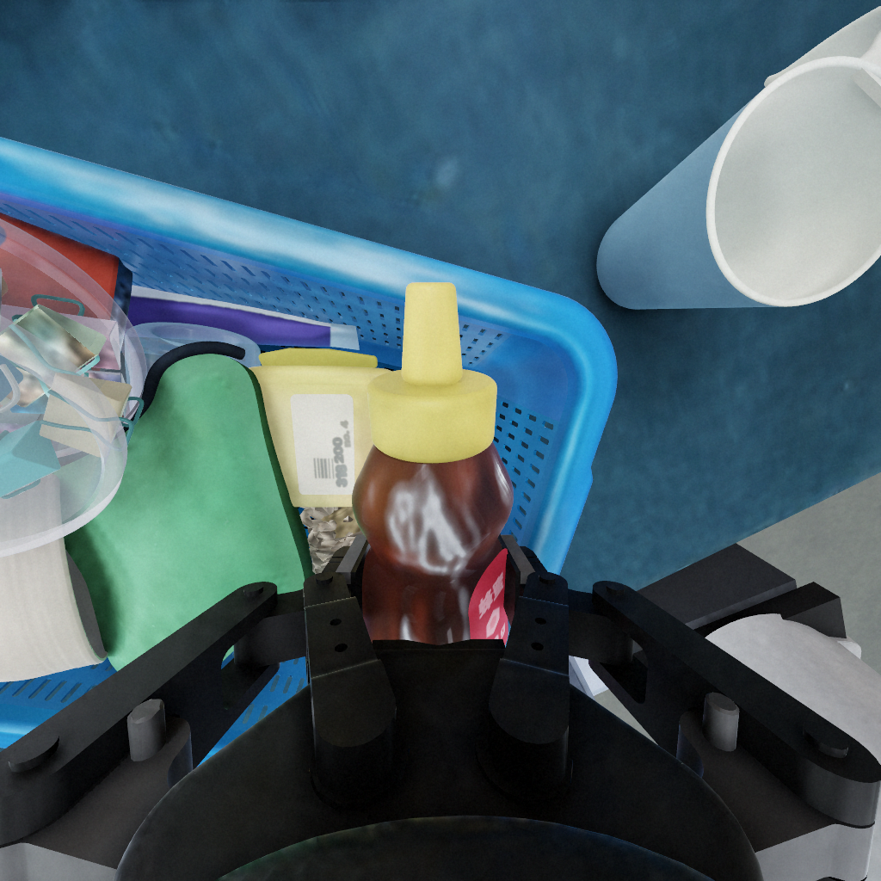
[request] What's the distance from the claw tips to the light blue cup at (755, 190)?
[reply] About 24 cm
